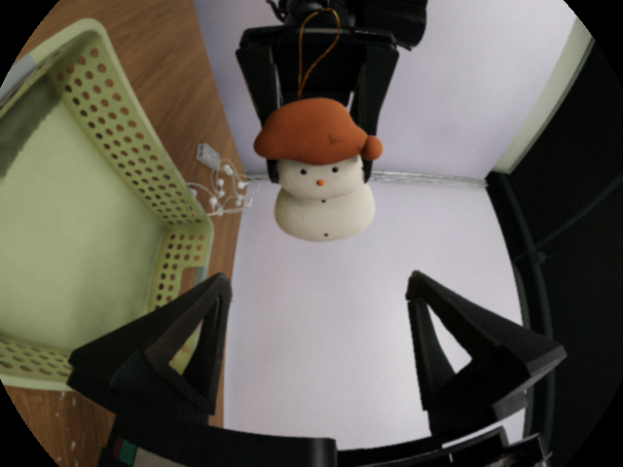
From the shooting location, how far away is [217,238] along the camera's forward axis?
1.696ft

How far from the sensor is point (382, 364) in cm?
52.4

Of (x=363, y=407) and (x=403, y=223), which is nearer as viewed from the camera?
(x=363, y=407)

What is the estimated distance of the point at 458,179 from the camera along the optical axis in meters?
0.774

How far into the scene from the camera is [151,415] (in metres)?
0.030

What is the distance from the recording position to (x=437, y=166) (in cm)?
74.3

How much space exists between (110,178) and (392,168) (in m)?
0.789

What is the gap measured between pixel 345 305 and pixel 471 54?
735mm

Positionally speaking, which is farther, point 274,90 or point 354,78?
point 354,78

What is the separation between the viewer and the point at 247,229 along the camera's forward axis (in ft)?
2.355

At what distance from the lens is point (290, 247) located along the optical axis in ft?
2.246

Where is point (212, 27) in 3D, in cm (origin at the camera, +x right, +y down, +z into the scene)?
(-21.8, -45.4, 35.0)

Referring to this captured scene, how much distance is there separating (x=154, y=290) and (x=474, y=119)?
2.832 feet

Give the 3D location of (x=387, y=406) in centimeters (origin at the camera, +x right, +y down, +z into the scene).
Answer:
(19.5, 44.1, 47.0)

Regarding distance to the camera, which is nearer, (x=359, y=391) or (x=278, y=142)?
(x=278, y=142)

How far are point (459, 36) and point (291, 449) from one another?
674 mm

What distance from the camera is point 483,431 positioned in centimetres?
38.7
